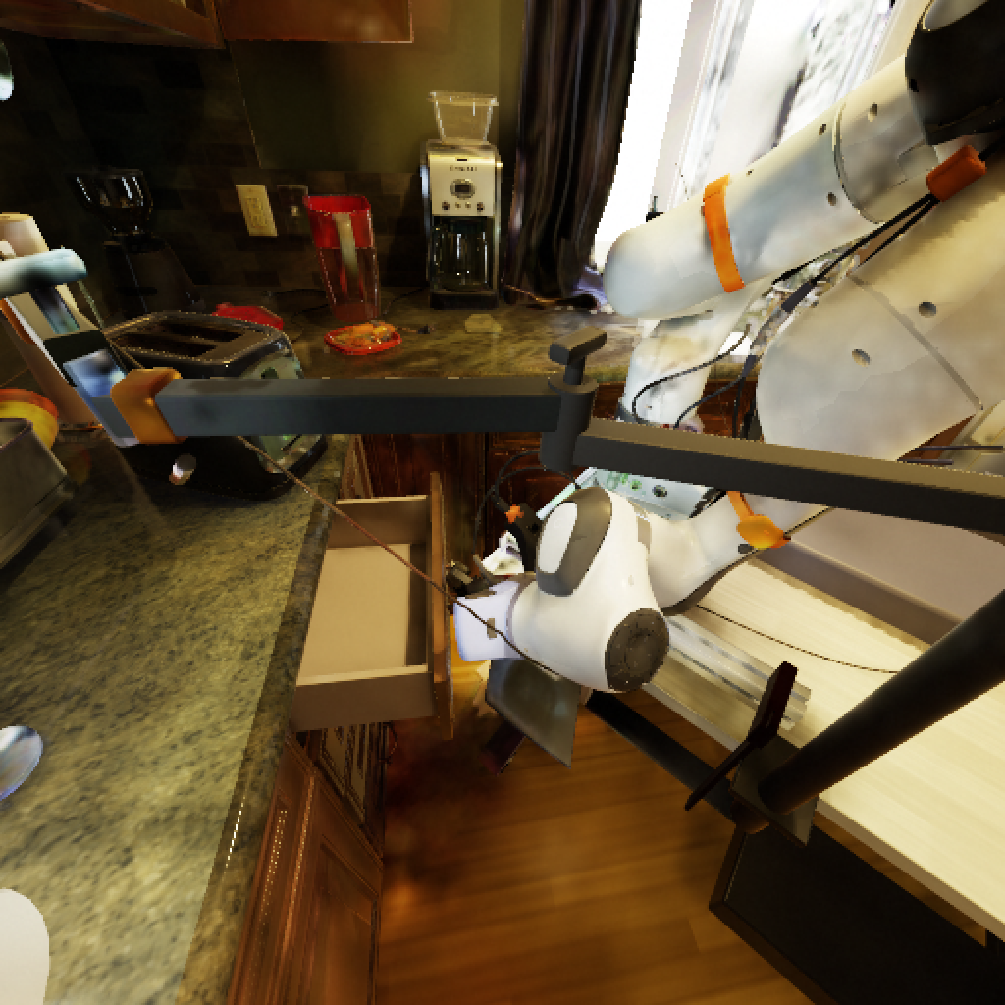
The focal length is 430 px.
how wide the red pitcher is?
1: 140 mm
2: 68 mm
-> 1
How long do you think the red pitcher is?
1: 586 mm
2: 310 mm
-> 2
